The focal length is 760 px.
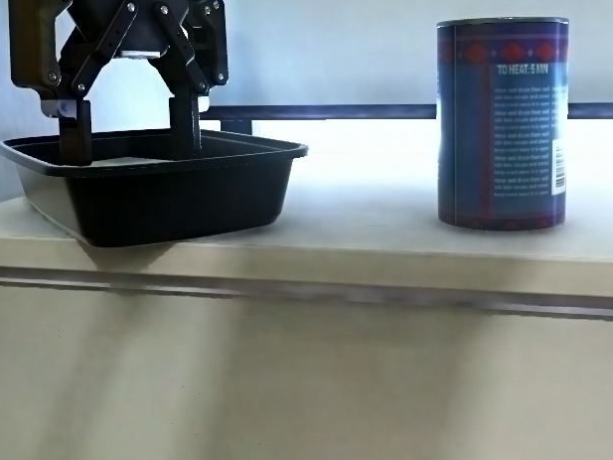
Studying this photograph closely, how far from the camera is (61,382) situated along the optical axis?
0.47 meters

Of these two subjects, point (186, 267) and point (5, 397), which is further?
point (5, 397)

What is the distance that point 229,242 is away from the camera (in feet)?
1.33

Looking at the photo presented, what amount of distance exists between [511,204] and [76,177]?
22.1 centimetres

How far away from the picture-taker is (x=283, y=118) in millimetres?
800

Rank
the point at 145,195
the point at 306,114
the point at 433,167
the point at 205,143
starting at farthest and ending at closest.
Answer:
the point at 306,114
the point at 433,167
the point at 205,143
the point at 145,195

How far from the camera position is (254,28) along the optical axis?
794 millimetres

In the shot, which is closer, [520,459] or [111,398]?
[520,459]

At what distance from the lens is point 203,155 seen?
0.56 m

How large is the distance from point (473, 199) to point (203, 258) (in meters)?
0.15

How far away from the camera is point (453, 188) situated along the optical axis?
415 mm

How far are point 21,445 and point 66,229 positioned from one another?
14.8 centimetres

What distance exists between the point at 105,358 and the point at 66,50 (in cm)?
18.1

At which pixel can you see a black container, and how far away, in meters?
(177, 198), 0.394 meters

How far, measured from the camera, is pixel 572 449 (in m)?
0.38

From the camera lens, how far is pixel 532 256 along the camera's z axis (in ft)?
1.17

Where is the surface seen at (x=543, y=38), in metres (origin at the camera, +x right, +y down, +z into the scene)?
(0.124, -0.100, 0.383)

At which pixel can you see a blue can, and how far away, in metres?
(503, 169), 0.396 metres

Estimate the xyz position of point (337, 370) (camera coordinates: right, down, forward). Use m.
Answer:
(0.017, 0.074, 0.411)
